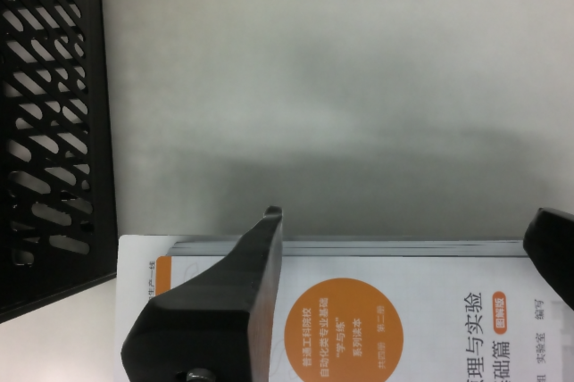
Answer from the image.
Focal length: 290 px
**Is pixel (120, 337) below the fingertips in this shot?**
yes

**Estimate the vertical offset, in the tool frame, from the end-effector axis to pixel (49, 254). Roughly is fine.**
down by 3 cm

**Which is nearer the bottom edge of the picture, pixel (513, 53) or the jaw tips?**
the jaw tips

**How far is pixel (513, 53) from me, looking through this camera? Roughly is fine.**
21 cm

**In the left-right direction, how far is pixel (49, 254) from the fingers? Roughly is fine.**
left by 17 cm

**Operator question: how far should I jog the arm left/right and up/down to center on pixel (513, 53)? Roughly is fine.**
right by 11 cm and up by 6 cm

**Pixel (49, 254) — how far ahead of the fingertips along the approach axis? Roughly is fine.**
1 cm

